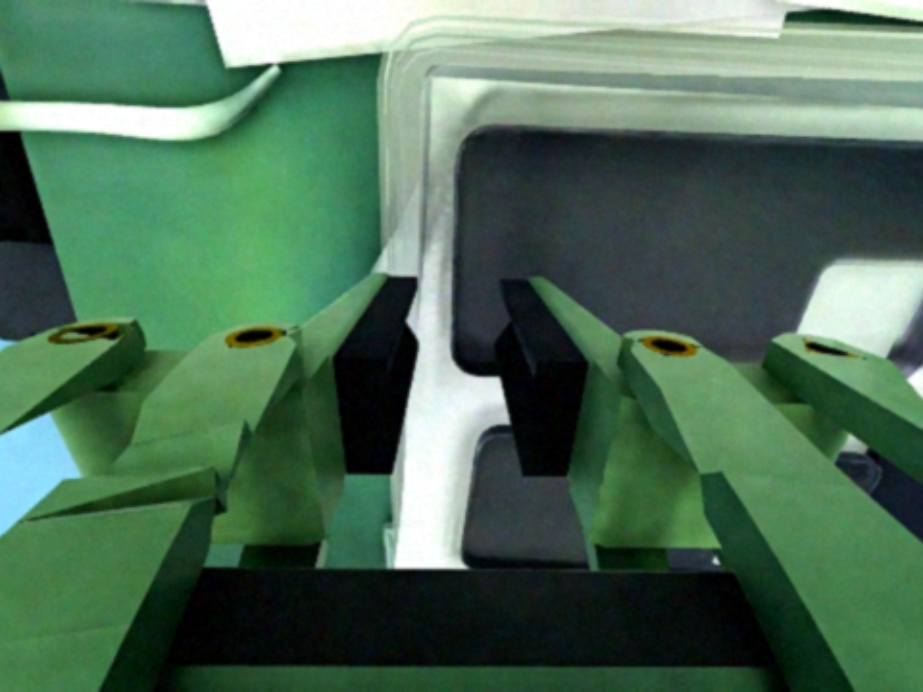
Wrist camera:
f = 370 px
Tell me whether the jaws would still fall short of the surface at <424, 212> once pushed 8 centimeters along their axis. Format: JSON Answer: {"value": false}
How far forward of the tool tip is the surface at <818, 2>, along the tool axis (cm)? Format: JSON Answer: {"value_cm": 7.1}
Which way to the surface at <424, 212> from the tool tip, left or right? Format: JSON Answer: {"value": "left"}
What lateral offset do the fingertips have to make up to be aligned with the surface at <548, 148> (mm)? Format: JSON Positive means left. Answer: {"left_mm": -28}
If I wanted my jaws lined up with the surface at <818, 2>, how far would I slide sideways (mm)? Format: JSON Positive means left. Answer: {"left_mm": -127}
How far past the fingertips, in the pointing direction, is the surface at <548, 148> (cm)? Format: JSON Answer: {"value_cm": 3.0}
